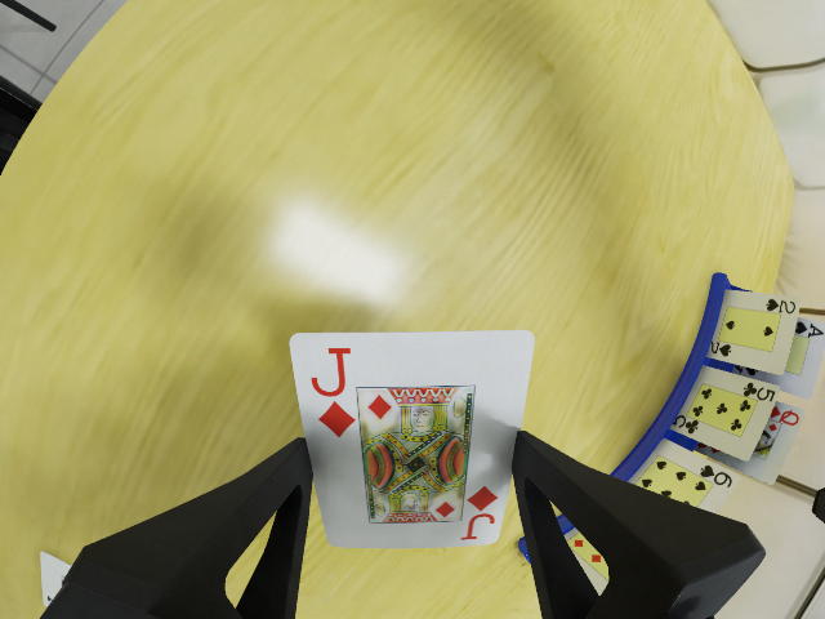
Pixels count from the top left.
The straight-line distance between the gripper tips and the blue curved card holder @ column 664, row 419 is 263 millimeters.
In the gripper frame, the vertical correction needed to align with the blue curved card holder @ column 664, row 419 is 99 millimeters down.
